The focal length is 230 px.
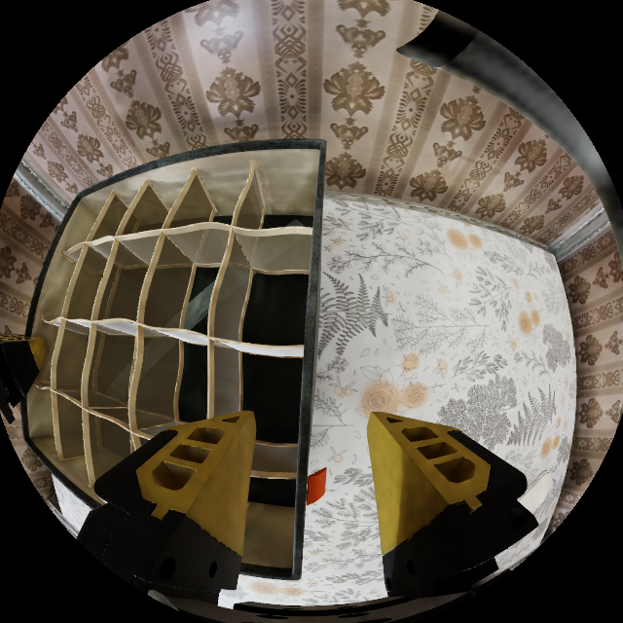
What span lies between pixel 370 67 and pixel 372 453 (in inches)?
12.79

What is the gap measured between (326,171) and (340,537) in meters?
0.499

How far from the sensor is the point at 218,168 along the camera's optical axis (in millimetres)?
176

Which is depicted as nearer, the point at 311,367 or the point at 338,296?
the point at 311,367

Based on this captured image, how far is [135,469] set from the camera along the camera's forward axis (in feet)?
0.113

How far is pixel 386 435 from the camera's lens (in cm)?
6.8

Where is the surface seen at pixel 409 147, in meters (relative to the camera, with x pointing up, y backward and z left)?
(0.224, -0.231, -0.133)

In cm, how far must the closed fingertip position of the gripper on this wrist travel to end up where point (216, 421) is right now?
4.2

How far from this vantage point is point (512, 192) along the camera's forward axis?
0.241 metres

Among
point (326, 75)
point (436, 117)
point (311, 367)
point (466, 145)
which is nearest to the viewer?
point (311, 367)

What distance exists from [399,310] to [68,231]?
0.436 metres

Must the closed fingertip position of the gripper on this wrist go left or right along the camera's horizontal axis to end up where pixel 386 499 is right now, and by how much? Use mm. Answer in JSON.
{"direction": "right", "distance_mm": 26}

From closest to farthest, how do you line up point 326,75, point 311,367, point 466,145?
point 311,367 → point 326,75 → point 466,145

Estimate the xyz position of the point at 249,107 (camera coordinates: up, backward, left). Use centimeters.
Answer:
(25.0, -18.9, 7.6)

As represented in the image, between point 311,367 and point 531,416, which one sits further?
point 531,416

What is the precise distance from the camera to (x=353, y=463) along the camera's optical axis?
0.669 feet

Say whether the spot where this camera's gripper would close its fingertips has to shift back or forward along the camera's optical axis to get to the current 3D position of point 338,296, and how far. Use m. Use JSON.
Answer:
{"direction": "forward", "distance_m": 0.168}

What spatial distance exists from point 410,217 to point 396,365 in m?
0.216

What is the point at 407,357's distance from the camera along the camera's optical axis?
0.238 m

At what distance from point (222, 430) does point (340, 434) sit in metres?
0.183

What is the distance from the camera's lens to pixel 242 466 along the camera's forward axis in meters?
0.067

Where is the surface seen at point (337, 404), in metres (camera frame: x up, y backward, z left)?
(-0.098, -0.224, -0.027)

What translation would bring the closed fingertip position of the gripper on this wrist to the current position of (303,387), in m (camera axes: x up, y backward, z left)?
(0.013, -0.009, 0.005)

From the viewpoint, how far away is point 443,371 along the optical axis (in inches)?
9.14

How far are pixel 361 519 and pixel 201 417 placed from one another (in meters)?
0.217

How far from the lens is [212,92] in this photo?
160mm
